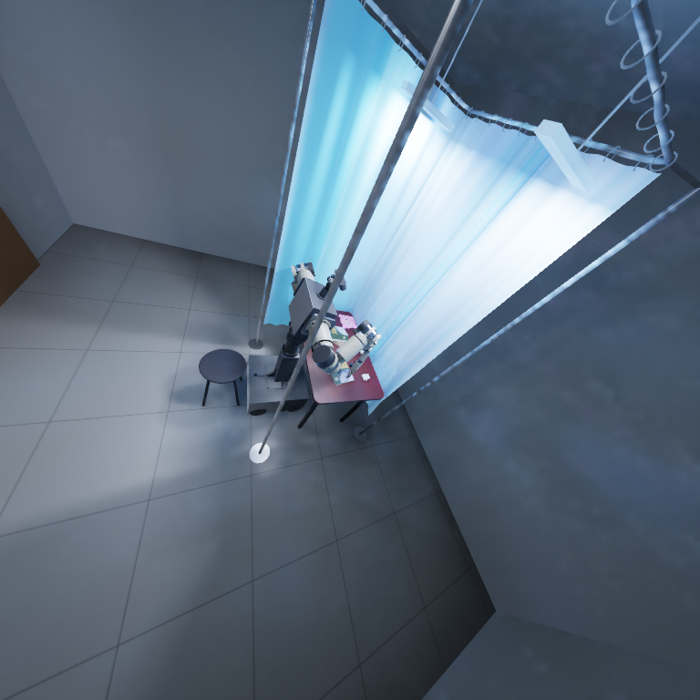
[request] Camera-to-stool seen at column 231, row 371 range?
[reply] ~1.60 m
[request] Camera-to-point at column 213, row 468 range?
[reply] ~1.55 m
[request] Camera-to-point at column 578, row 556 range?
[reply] ~1.37 m
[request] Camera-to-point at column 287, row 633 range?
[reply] ~1.24 m
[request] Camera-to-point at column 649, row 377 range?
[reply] ~1.16 m
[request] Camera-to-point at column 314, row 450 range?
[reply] ~1.94 m
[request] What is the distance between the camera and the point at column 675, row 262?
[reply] ~1.11 m
